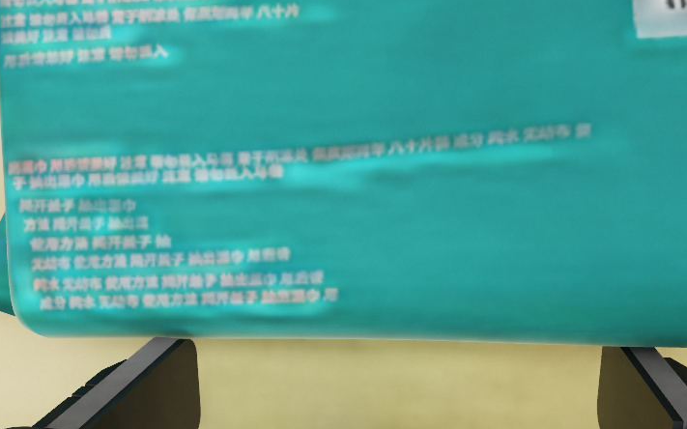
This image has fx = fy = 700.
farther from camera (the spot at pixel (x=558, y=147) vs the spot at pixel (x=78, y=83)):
The spot at pixel (x=78, y=83)
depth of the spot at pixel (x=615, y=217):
4.5 inches
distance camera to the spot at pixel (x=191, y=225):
5.2 inches
